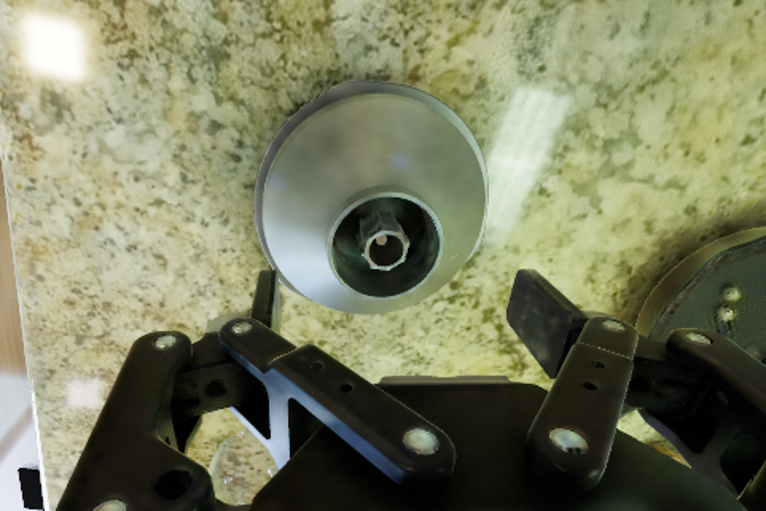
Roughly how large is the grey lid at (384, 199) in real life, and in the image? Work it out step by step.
Real size ≈ 13.0 cm
Edge pixels: (254, 183), (487, 212)
Apparent size = √((487 - 254)² + (212 - 183)²) = 235 px
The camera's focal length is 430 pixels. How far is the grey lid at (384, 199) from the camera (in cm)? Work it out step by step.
Depth = focal length · real size / apparent size = 430 · 13.0 / 235 = 23.8 cm
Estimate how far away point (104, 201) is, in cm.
27.3
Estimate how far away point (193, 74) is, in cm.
24.0
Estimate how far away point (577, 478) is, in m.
0.07
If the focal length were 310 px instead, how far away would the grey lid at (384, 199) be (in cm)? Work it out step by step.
Depth = focal length · real size / apparent size = 310 · 13.0 / 235 = 17.1 cm
